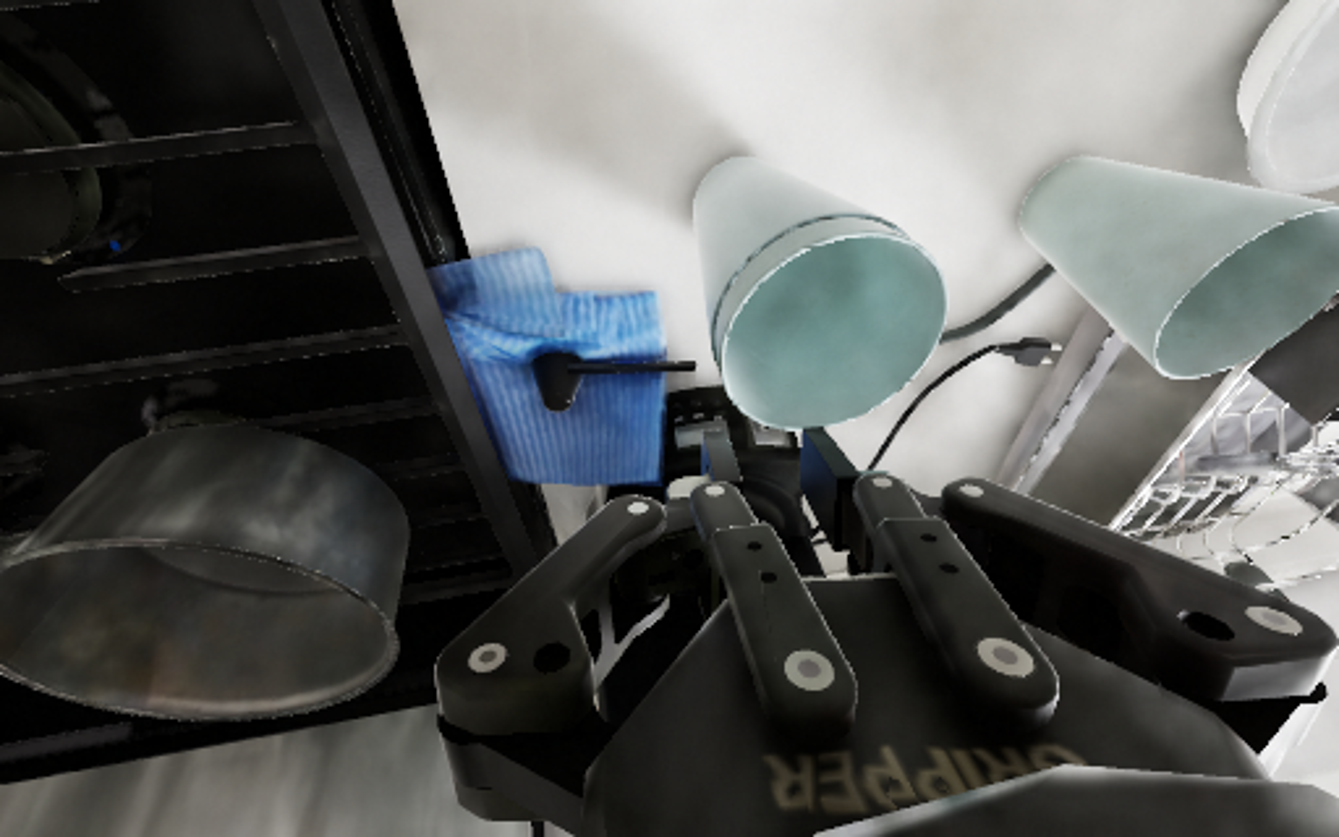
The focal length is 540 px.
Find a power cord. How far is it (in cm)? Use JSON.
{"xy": [1036, 354], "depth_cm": 41.0}
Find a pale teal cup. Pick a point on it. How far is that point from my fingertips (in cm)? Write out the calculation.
Where the fingertips would meet: pixel (759, 448), depth ≈ 16.6 cm
Pale teal cup: pixel (856, 283), depth ≈ 25.0 cm
Ahead = object depth - fingertip depth = 25.0 - 16.6 = 8.4 cm
Right of the fingertips ≈ 5.9 cm
Down from the fingertips ≈ -7.2 cm
Straight-line distance = sqrt(ahead^2 + right^2 + down^2) = sqrt(8.4^2 + 5.9^2 + (-7.2)^2) = 12.5 cm
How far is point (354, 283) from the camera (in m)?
0.335
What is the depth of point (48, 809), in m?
0.371
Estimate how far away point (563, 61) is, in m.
0.251
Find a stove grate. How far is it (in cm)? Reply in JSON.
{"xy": [380, 207], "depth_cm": 24.6}
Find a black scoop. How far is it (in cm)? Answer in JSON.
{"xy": [550, 367], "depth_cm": 33.9}
